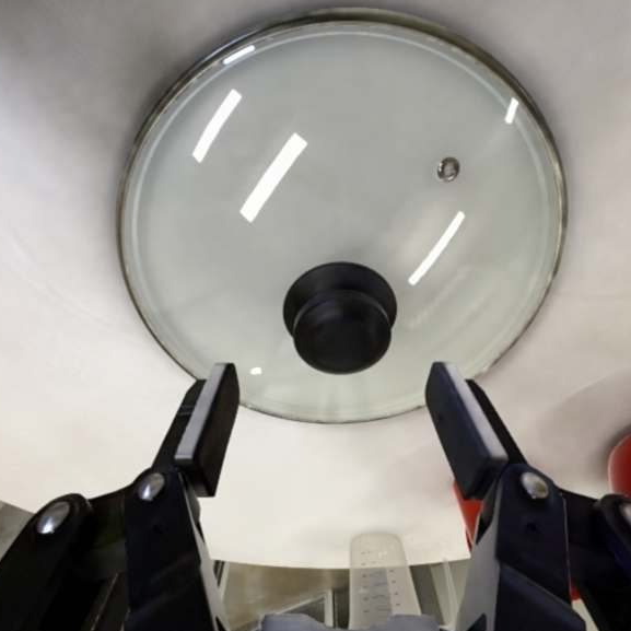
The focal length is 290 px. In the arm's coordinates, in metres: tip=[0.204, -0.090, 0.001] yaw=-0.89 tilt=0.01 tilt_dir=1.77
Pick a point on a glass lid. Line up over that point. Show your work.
Glass lid: pixel (266, 168)
Where the gripper would land: (330, 342)
Error right in the image ≈ -0.028 m
Error up in the image ≈ 0.067 m
Image right, in the arm's axes = (cos(yaw), sin(yaw)) = (cos(-0.89), sin(-0.89)) = (0.629, -0.777)
Image up, in the arm's axes = (-sin(yaw), cos(yaw)) = (0.777, 0.629)
Move = error right · image right + error up · image up = -0.028 · (0.629, -0.777) + 0.067 · (0.777, 0.629) = (0.034, 0.064) m
New position = tip + move = (0.204, -0.090) + (0.034, 0.064) = (0.238, -0.026) m
Length of the move = √(0.034² + 0.064²) = 0.072 m
Lined up before moving (within 0.02 m)? 0.072 ≥ 0.02, so no
